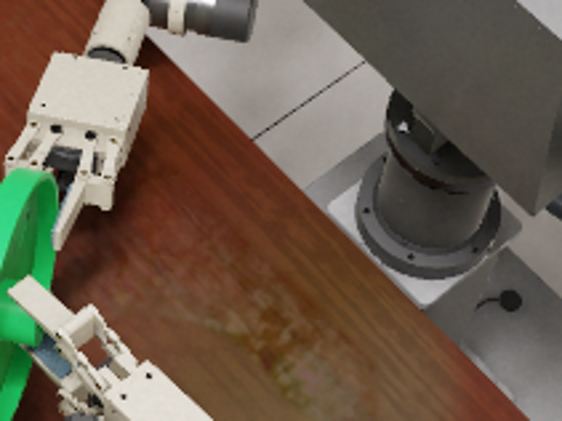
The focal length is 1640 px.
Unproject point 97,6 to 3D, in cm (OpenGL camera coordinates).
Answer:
(-18.0, 19.9, -159.8)

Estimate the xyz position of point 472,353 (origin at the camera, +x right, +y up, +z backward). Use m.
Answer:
(0.224, -0.166, -1.932)

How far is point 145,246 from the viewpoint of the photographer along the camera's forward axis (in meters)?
1.47

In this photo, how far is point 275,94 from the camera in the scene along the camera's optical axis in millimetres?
2464

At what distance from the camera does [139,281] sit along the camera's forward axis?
1452 millimetres

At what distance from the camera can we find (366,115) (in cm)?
246.1

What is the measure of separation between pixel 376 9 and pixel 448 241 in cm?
37.4

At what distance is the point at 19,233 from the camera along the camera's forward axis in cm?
120.2

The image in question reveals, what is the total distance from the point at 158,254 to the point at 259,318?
10.8 centimetres

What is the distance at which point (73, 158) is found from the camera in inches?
51.20

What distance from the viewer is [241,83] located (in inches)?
97.15

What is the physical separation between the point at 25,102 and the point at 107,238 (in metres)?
0.16

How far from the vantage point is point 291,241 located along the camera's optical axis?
148.8 cm

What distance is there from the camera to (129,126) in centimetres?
131.8

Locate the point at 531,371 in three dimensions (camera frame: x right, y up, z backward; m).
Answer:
(0.294, -0.189, -1.938)

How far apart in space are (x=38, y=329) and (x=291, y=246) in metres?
0.35
